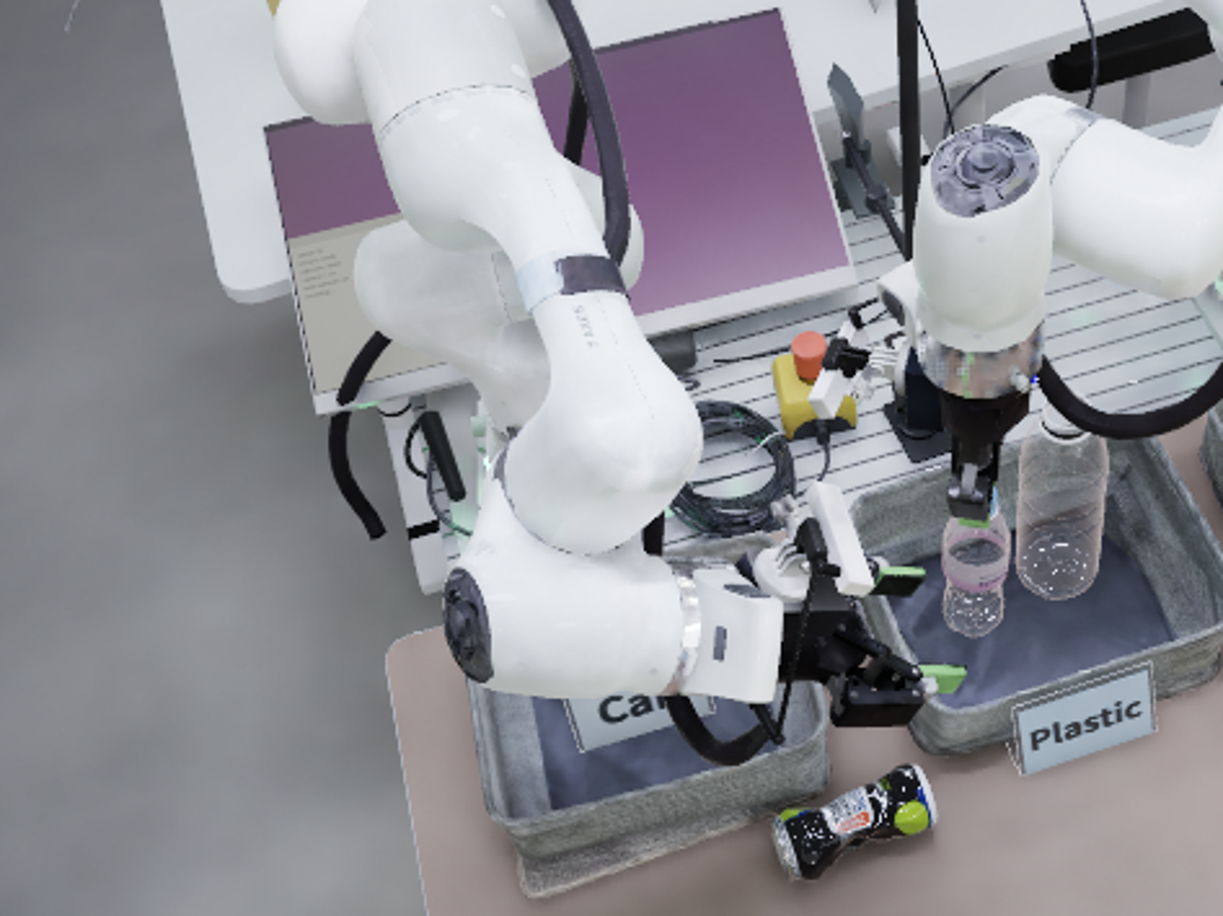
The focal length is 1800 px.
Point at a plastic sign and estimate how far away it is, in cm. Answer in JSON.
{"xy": [1063, 736], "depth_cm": 147.9}
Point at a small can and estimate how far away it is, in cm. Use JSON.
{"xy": [833, 826], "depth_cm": 143.2}
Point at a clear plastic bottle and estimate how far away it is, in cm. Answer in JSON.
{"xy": [963, 547], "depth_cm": 140.9}
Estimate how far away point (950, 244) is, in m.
1.13
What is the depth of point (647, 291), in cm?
195.6
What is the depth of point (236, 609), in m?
2.73
